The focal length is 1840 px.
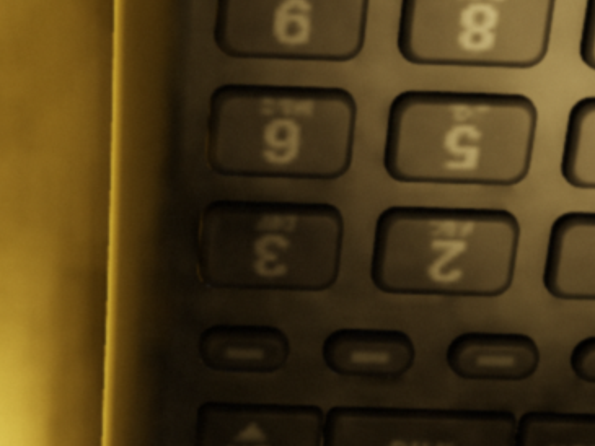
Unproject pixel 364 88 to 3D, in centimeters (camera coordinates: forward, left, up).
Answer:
(13.9, -0.5, 1.0)

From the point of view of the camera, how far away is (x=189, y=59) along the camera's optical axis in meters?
0.136

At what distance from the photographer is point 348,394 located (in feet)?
0.486

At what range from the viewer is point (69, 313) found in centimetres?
16.9

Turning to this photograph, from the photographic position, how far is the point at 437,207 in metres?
0.143

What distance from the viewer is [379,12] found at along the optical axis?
5.37 inches

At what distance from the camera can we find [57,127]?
0.162 metres

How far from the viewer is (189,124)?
5.43 inches

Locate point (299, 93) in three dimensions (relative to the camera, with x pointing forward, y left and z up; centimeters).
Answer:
(13.7, 0.0, 1.0)

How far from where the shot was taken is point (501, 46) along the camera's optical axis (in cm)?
13.7

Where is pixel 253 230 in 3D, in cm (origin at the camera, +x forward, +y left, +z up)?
(14.0, 0.3, -0.1)

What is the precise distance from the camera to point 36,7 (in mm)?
158
